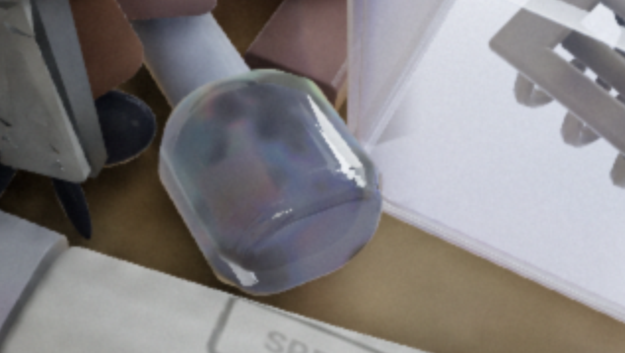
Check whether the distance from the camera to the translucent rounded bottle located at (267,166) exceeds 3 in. yep
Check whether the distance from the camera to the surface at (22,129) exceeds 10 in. nope
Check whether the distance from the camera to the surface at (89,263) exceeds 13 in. nope
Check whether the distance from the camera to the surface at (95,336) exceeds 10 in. nope
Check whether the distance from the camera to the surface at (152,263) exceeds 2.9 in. yep
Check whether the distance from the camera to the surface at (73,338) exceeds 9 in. nope
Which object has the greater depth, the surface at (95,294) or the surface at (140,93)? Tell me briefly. the surface at (140,93)
